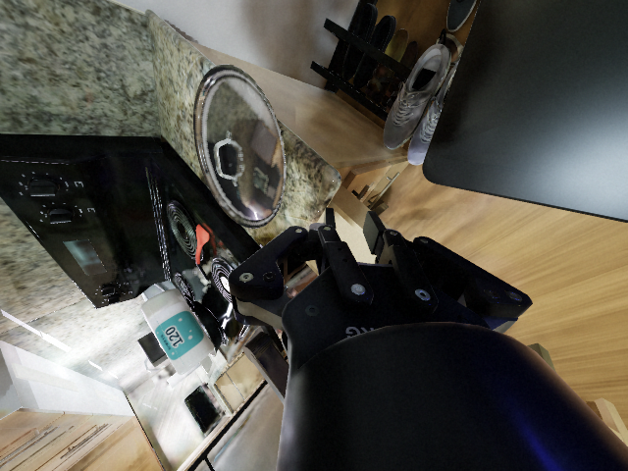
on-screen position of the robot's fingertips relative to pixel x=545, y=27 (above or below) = below
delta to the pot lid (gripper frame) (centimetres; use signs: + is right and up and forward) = [-18.8, 3.0, 25.9]
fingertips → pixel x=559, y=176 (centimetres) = 17.7
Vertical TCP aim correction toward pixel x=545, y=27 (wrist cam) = up
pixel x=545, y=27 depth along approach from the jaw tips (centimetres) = 4.5
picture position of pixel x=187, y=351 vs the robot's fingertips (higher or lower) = lower
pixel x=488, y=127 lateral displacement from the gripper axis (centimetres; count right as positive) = 12.6
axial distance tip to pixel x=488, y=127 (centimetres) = 4.6
